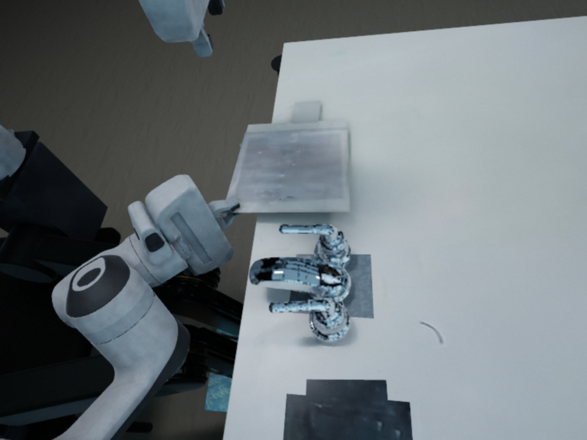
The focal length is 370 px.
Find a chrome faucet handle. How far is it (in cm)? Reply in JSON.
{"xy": [329, 312], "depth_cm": 44.1}
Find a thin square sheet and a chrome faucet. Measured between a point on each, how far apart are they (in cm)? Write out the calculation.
Thin square sheet: pixel (300, 160), depth ≈ 64.6 cm
Chrome faucet: pixel (329, 285), depth ≈ 49.5 cm
Difference across the image ≈ 19.2 cm
Depth difference = 64.6 − 49.5 = 15.1 cm
Total distance = √(difference across the image² + depth difference²) = √(19.2² + 15.1²) = 24.4 cm
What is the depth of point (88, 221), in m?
0.95
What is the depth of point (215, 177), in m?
1.59
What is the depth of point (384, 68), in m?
0.77
